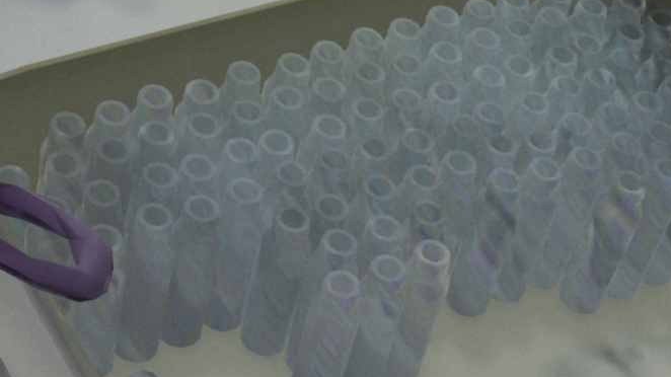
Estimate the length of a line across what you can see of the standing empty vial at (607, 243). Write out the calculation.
Actual span ≈ 1.7 cm
Edge pixels: (581, 232), (626, 251)
Span in pixels = sqrt((626 - 581)^2 + (251 - 232)^2) = 49 px
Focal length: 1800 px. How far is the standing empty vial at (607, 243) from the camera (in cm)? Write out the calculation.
Depth = focal length * actual span / span in pixels = 1800 * 1.7 / 49 = 62.4 cm
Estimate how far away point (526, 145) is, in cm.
59.6
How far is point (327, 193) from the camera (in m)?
0.56
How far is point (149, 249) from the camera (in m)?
0.55
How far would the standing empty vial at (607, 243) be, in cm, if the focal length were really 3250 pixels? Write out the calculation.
Depth = focal length * actual span / span in pixels = 3250 * 1.7 / 49 = 112.8 cm
